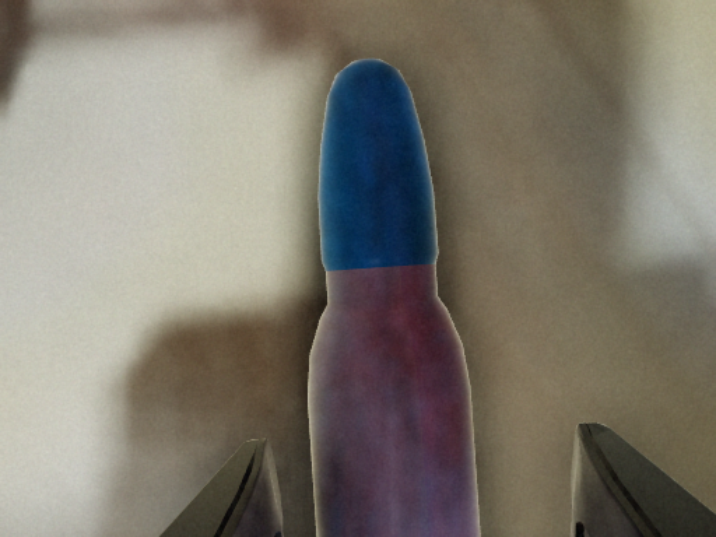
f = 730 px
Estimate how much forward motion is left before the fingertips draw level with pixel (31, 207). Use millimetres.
about 27 mm
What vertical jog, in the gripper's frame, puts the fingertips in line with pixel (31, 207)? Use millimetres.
up by 26 mm
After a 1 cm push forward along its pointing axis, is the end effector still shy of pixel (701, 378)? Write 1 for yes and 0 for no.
1
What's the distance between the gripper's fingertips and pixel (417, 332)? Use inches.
about 0.8 in
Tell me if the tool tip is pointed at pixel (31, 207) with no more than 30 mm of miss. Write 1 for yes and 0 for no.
0
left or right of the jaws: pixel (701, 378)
right
